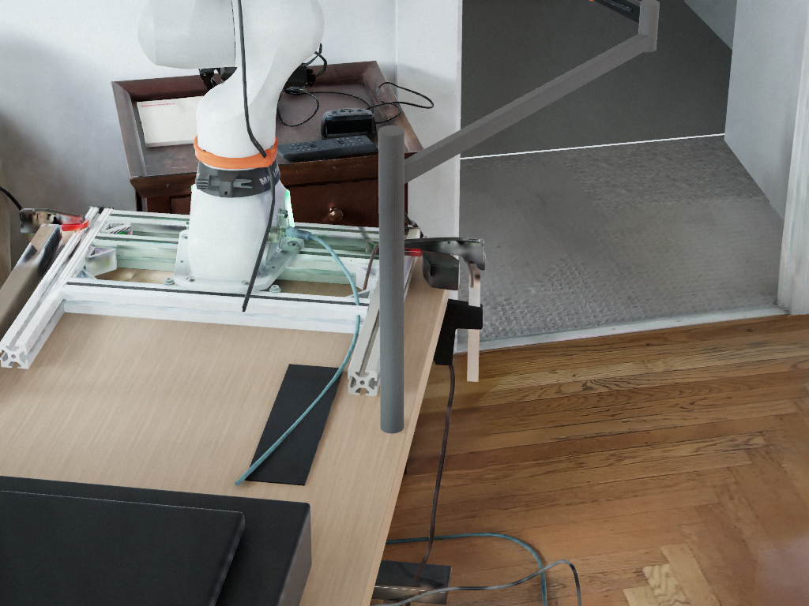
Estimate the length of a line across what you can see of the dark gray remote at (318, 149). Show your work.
Actual size ≈ 17.3 cm
Edge pixels: (280, 154), (374, 144)
Apparent size = √((374 − 280)² + (154 − 144)²) = 95 px
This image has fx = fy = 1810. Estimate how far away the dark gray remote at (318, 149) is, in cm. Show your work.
Distance = focal length × actual size ÷ apparent size = 1810 × 17.3 ÷ 95 = 329.6 cm
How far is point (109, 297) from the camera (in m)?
2.529
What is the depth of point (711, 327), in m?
3.945
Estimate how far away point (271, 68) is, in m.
2.479
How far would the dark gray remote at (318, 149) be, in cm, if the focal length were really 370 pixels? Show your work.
Distance = focal length × actual size ÷ apparent size = 370 × 17.3 ÷ 95 = 67.4 cm
